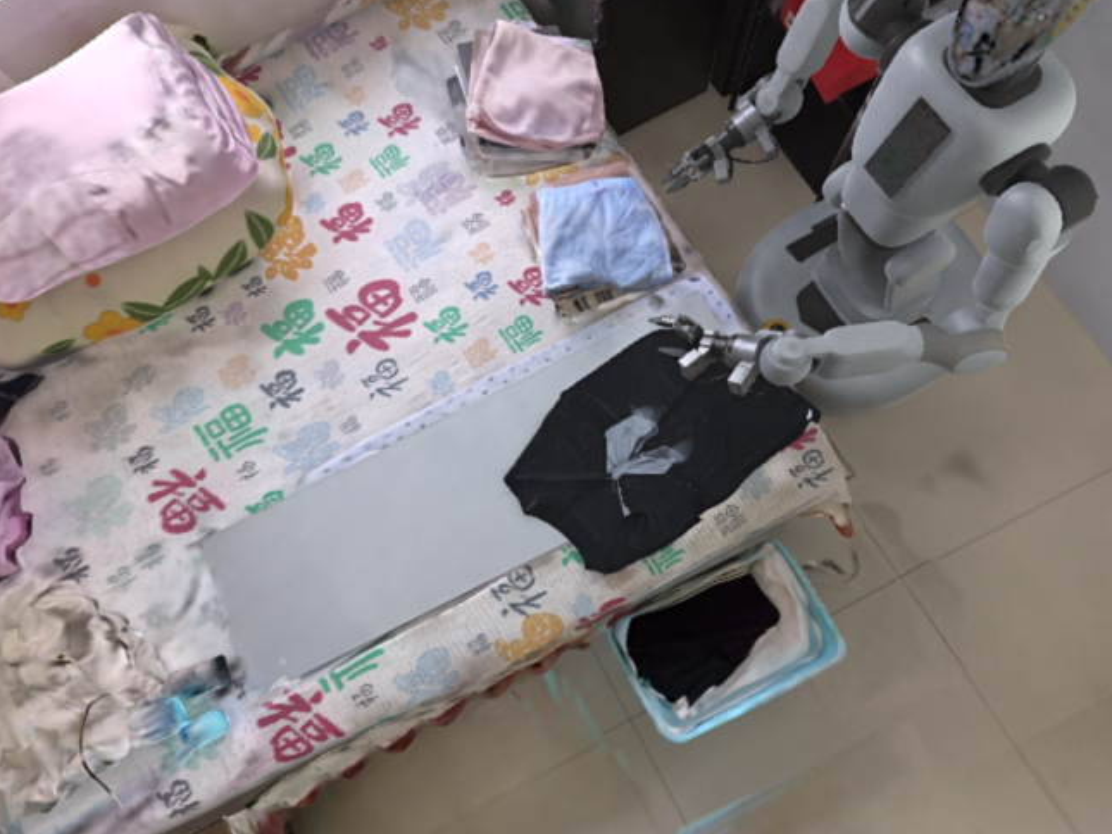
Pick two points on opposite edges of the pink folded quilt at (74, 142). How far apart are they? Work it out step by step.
Real span ≈ 45.8 cm
Edge pixels: (37, 75), (137, 253)
Span in the image = √((137 − 37)² + (253 − 75)²) = 204 px
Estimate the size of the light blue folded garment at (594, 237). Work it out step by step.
Real span ≈ 29.8 cm
Edge pixels: (539, 242), (663, 231)
Span in the image = √((663 − 539)² + (242 − 231)²) = 124 px
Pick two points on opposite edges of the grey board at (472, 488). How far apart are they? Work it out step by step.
Real span ≈ 39.7 cm
Edge pixels: (438, 420), (512, 568)
Span in the image = √((512 − 438)² + (568 − 420)²) = 165 px
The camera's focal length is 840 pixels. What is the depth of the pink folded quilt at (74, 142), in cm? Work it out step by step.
Depth = focal length × real span / span in the image = 840 × 45.8 / 204 = 188.6 cm
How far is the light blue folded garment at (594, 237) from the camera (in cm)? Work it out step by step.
Depth = focal length × real span / span in the image = 840 × 29.8 / 124 = 201.9 cm
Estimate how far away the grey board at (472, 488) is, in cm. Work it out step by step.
Depth = focal length × real span / span in the image = 840 × 39.7 / 165 = 202.1 cm
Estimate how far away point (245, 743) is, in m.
1.910
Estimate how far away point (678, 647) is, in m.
1.997
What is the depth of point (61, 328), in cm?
210.3
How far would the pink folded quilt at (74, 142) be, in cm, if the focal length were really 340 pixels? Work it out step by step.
Depth = focal length × real span / span in the image = 340 × 45.8 / 204 = 76.3 cm
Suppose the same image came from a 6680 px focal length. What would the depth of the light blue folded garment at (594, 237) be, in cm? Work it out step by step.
Depth = focal length × real span / span in the image = 6680 × 29.8 / 124 = 1605.4 cm
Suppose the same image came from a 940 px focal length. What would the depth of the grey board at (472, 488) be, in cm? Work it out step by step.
Depth = focal length × real span / span in the image = 940 × 39.7 / 165 = 226.2 cm
